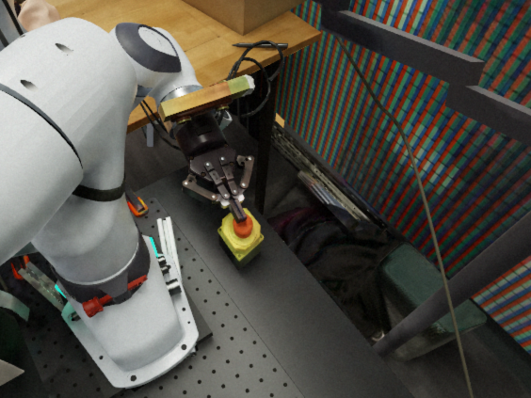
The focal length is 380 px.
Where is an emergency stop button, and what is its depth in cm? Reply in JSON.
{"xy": [242, 236], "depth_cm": 60.9}
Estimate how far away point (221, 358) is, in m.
0.591
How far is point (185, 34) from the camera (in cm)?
98.1
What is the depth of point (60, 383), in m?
0.572
